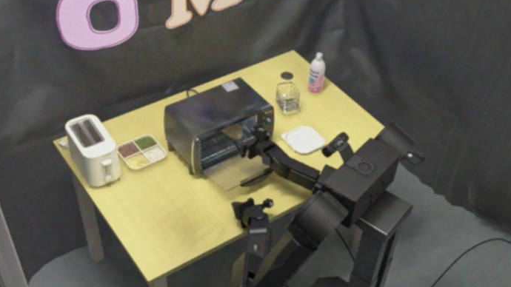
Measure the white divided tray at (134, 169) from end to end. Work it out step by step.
Physical size ≈ 15.8 cm
Opposite edges: (123, 160), (159, 144)
Size in the image = √((159 - 123)² + (160 - 144)²) = 39 px
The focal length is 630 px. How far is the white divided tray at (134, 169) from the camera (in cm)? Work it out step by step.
Distance from the camera = focal length · physical size / size in the image = 630 · 15.8 / 39 = 255.2 cm
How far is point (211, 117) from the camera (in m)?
2.38
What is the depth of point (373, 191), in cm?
184.2
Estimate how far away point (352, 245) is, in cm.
319.0
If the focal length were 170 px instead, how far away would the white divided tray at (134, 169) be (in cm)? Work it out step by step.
Distance from the camera = focal length · physical size / size in the image = 170 · 15.8 / 39 = 68.9 cm
